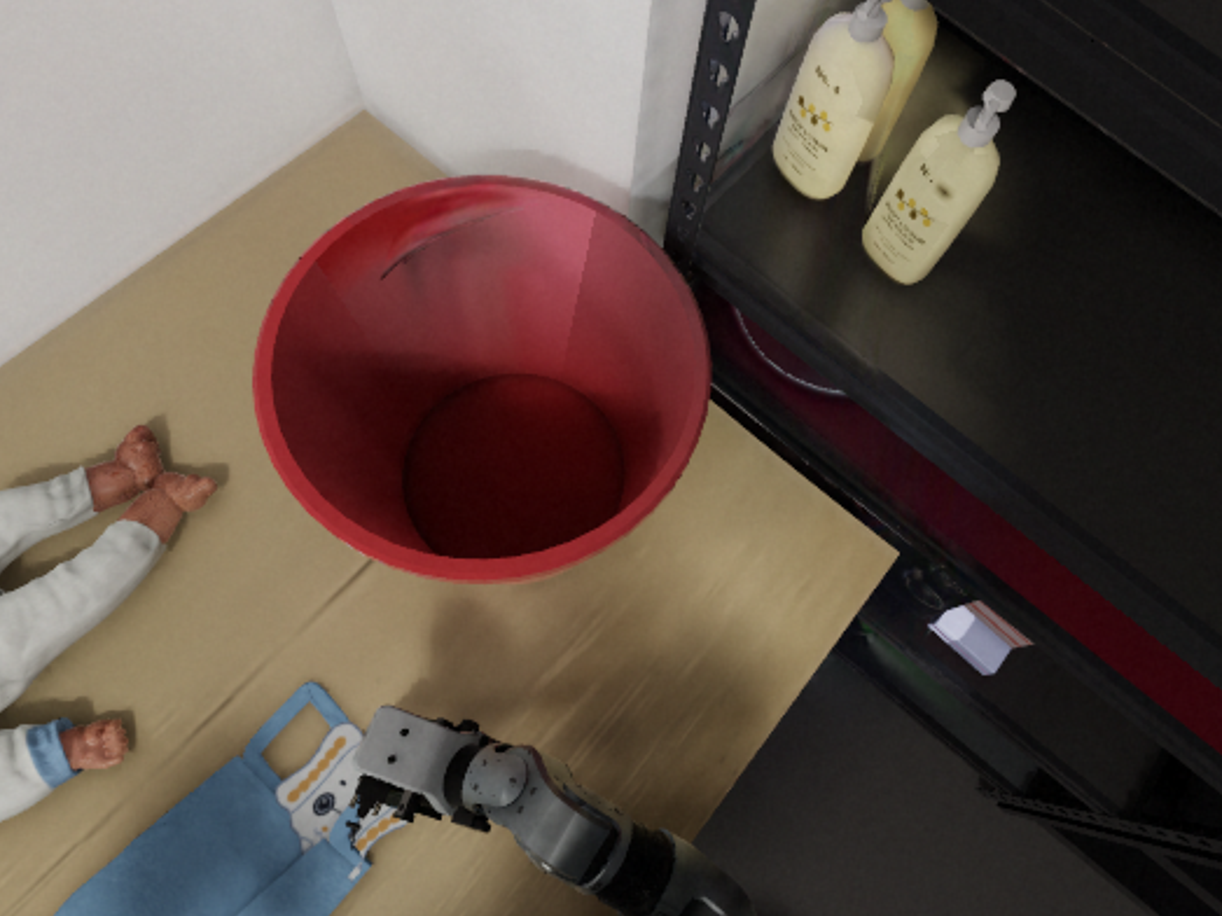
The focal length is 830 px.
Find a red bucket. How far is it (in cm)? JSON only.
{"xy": [566, 417], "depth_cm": 89.1}
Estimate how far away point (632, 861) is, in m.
0.587
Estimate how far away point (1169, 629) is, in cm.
69.2
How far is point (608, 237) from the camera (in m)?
0.672
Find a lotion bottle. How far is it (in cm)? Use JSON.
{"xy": [947, 178], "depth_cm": 60.8}
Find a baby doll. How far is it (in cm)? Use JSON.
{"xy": [15, 629], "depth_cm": 68.2}
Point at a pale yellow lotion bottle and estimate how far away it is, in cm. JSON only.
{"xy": [828, 129], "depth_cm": 66.7}
